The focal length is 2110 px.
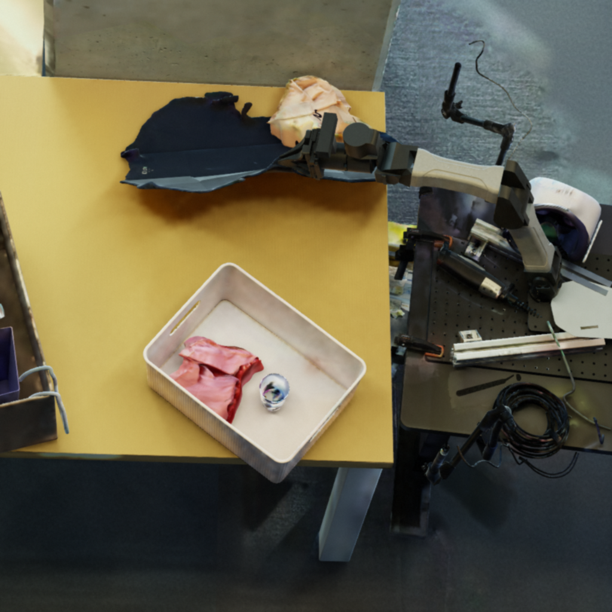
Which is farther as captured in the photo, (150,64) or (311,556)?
(311,556)

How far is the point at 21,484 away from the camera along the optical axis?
5.129 m

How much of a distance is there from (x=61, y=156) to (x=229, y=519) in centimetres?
102.8

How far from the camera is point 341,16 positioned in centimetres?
456.0

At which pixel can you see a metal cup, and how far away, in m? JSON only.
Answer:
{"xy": [274, 393], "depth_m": 4.477}

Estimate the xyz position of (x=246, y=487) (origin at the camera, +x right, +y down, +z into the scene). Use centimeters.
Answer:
(-14.6, 44.5, 517.9)

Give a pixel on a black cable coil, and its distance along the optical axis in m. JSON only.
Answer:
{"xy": [551, 438], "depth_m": 4.474}

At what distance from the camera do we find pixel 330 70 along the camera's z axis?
4763 mm

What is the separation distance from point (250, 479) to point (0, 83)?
1163 millimetres

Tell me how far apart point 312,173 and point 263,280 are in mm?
364

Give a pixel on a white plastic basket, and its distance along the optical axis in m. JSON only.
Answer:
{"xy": [297, 421], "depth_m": 4.462}

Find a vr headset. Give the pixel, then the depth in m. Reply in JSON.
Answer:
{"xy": [565, 214], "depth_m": 4.569}

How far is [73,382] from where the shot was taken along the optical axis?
4.463 meters

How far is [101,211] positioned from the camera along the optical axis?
15.220 ft

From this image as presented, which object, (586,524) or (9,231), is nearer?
(9,231)

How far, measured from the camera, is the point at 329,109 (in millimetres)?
4695

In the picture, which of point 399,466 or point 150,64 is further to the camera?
point 399,466

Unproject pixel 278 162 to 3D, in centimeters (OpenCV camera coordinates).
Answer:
(-5.6, -29.6, 437.1)

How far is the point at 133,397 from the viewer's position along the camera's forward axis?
4.461m

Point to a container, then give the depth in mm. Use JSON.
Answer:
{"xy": [8, 390], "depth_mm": 4433}

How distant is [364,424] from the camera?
4483mm

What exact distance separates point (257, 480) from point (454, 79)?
46.62 inches
